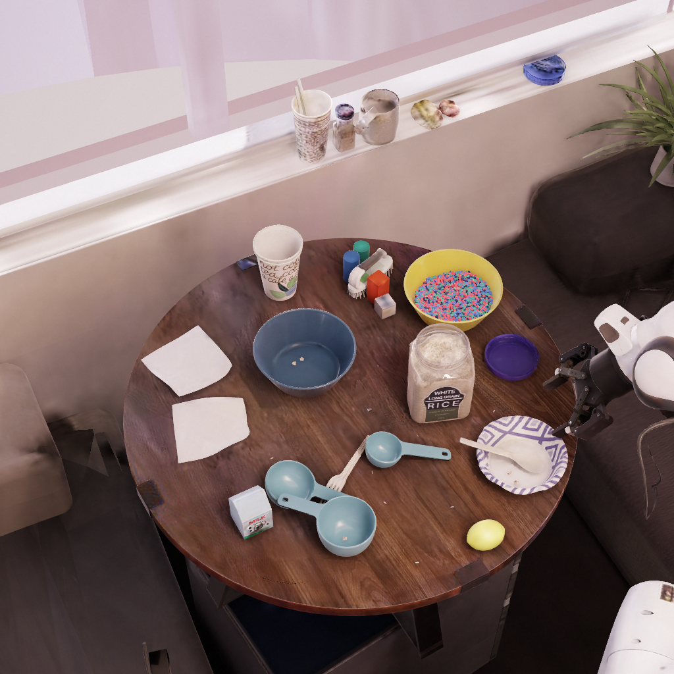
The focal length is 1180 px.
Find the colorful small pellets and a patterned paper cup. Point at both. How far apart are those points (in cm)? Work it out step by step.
Colorful small pellets: at (439, 280), depth ≈ 215.8 cm
Patterned paper cup: at (274, 241), depth ≈ 213.3 cm
Offset across the image ≈ 30.7 cm
Depth offset = 215.8 − 213.3 = 2.5 cm
Straight-line distance = √(offset across the image² + depth offset²) = √(30.7² + 2.5²) = 30.8 cm
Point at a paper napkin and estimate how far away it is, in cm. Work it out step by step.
Pixel: (195, 425)
Opposite edges: (174, 433), (246, 421)
Size in pixels = √((246 − 174)² + (433 − 421)²) = 73 px
Actual size ≈ 12.2 cm
Depth = focal length × actual size ÷ size in pixels = 1180 × 12.2 ÷ 73 = 197.2 cm
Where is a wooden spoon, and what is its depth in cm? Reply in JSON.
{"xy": [529, 461], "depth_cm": 193.4}
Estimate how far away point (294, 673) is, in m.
2.156
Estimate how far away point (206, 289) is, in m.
2.175
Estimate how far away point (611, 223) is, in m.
2.945
